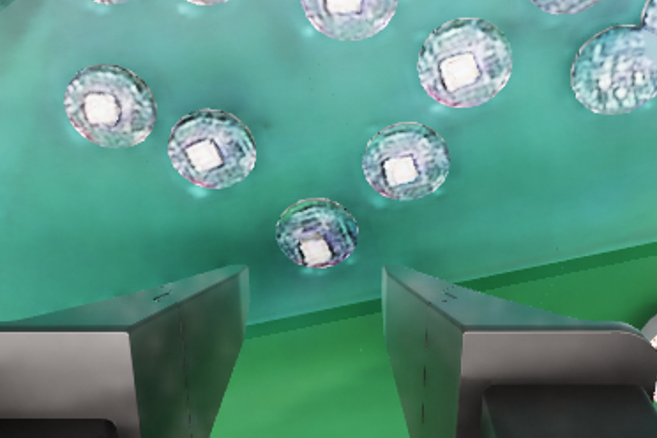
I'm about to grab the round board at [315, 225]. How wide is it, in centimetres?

about 2.1 cm

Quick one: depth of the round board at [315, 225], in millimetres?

about 185 mm

